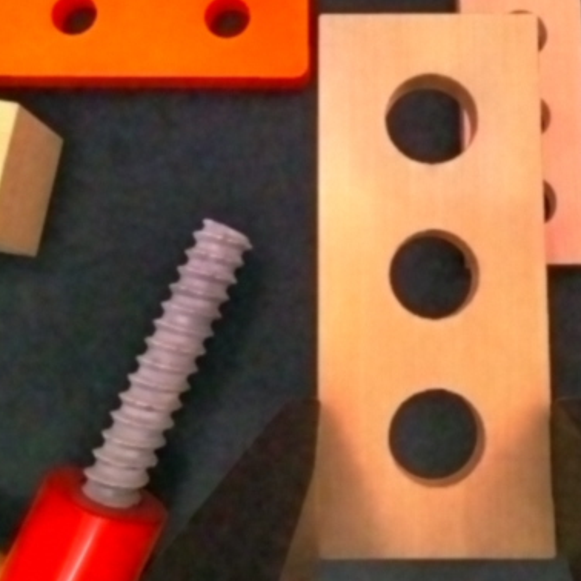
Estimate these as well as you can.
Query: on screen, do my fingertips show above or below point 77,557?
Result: Above.
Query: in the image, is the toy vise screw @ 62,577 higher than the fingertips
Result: No.
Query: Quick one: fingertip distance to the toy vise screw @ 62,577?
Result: 3.0 inches.
